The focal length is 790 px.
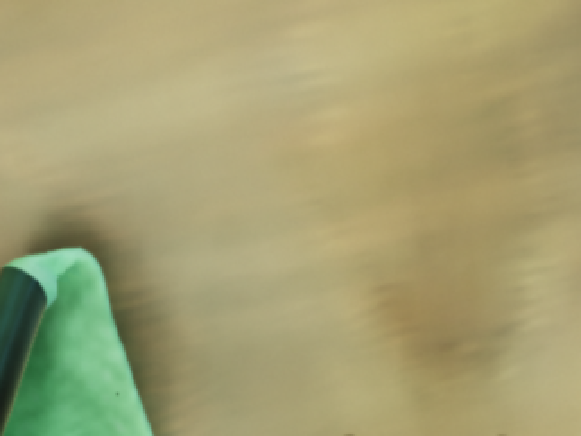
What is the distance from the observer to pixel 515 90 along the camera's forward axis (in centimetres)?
12.7

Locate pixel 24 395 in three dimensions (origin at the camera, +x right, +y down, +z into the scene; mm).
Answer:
(-44, 29, 142)

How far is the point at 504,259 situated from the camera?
134mm

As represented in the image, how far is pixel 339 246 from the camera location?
0.136 m

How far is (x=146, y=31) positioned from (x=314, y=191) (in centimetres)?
3.8

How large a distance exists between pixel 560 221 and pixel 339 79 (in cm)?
4.5

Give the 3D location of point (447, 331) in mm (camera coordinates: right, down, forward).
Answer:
(27, 20, 138)

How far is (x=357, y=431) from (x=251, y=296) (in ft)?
0.101

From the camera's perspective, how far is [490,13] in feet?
0.409

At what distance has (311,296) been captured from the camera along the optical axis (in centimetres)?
13.8

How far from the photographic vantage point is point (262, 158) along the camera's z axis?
0.436 feet

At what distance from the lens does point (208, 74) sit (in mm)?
130

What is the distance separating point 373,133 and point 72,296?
0.185 ft

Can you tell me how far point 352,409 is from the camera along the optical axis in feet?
0.468

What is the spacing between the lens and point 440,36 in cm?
12.6

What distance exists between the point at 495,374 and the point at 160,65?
7.8cm

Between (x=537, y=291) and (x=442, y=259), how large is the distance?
18 millimetres

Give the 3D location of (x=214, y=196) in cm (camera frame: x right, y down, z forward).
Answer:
(-1.3, -0.4, 13.5)
